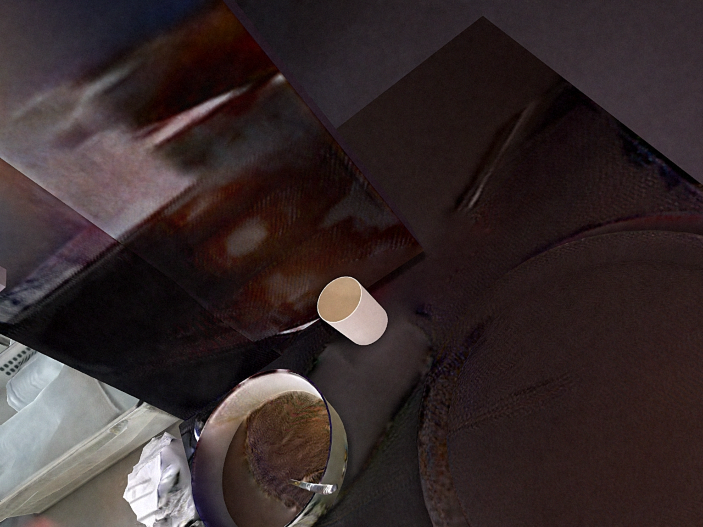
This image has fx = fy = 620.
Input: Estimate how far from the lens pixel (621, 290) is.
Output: ~25.3 in
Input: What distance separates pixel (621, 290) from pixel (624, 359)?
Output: ~3.0 in
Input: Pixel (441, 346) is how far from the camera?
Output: ~27.6 in
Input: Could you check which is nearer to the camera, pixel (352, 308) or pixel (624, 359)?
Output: pixel (624, 359)
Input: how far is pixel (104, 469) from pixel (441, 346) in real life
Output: ~23.7 in
